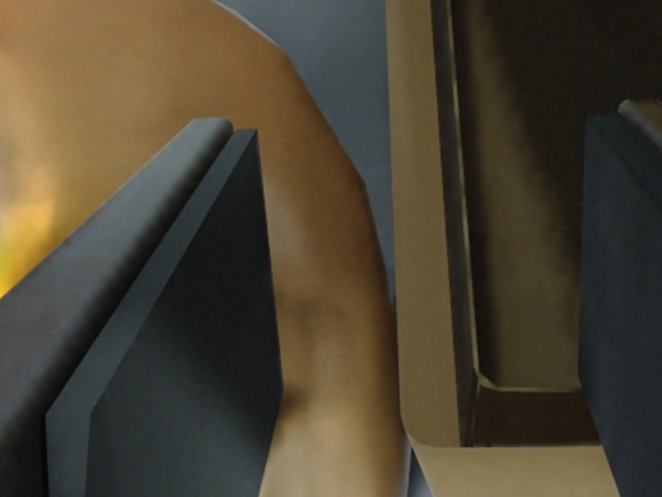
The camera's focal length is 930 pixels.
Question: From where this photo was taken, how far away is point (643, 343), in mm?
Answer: 66 mm, roughly.

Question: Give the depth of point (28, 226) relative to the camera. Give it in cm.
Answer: About 13.1 cm from the camera.

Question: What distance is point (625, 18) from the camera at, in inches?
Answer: It's 8.1 in away.

